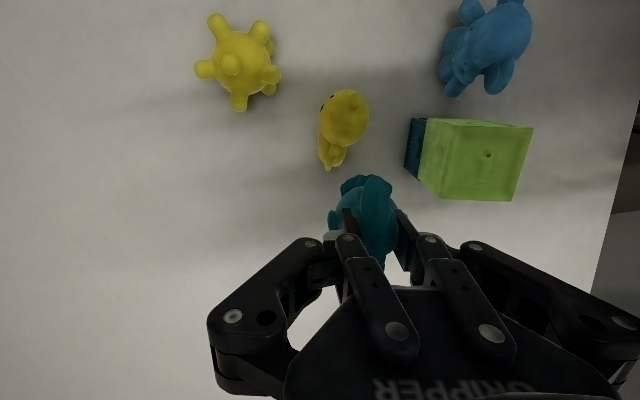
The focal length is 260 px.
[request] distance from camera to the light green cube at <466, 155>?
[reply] 186 mm
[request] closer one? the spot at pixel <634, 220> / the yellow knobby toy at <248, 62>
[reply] the yellow knobby toy at <248, 62>
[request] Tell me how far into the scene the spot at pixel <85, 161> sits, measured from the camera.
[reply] 299 mm
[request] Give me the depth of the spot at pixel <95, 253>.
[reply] 345 mm
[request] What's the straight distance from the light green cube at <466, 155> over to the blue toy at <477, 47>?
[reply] 78 mm
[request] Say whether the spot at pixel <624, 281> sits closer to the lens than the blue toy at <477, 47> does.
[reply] nope
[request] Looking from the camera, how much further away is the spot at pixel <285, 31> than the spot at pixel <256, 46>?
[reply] 33 mm
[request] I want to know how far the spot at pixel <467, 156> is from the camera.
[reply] 187 mm
